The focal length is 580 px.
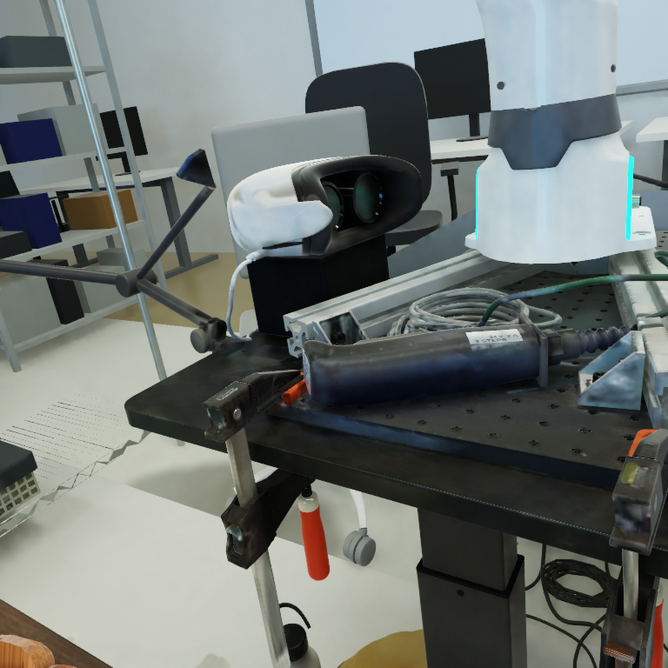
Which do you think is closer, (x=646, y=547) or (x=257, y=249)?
(x=646, y=547)

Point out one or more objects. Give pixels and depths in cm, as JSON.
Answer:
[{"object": "headset", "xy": [297, 224], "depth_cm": 52.1}, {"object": "black elongated block", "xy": [380, 370], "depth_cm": 41.9}, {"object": "white cable", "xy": [250, 333], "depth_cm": 65.1}]

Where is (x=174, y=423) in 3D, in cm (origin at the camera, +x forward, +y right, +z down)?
(48.4, -13.3, 7.4)

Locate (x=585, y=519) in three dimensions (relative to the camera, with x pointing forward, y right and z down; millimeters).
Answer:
(314, 136, 100)

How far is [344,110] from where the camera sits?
1.563 metres

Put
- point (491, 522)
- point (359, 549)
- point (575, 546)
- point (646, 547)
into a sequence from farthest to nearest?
point (359, 549)
point (491, 522)
point (575, 546)
point (646, 547)

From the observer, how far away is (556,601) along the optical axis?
1176mm

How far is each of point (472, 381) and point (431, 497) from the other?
0.333 feet

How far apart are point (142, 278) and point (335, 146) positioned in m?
0.983

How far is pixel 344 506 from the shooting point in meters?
1.549

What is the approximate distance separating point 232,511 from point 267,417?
0.253ft

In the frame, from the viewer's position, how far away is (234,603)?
1.289 meters

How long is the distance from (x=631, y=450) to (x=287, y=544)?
4.061 feet

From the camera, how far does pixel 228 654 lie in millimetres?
1166

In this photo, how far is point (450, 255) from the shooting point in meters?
0.877

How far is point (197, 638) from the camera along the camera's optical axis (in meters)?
1.212

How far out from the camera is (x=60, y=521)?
166.3 centimetres

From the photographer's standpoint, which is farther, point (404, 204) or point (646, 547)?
point (404, 204)
